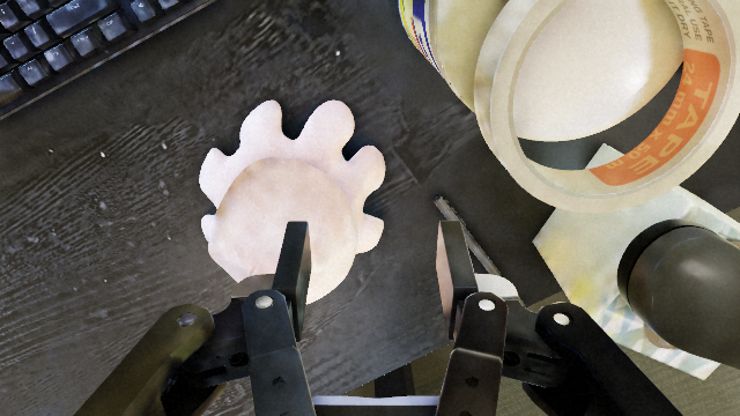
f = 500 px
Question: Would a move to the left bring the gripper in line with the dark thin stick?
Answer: no

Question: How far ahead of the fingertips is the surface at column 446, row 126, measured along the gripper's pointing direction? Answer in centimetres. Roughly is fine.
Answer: 26

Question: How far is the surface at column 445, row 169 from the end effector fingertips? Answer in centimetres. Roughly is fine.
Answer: 28

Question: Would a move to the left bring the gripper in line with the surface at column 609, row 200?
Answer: no

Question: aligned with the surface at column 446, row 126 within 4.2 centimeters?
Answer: no

